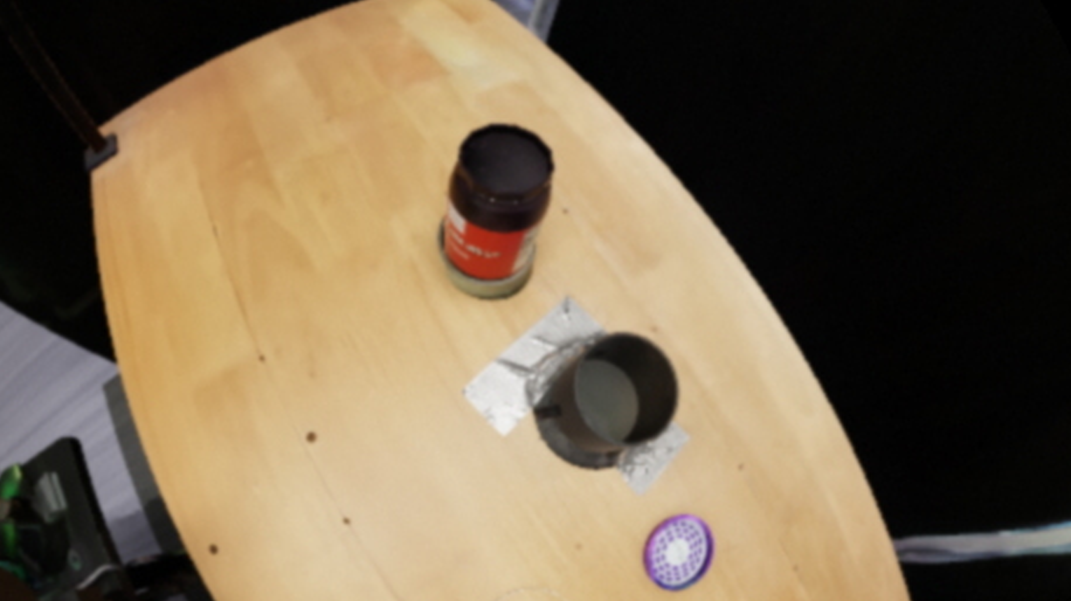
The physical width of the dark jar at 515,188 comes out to 67 mm.
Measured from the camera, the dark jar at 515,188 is 259 mm away.
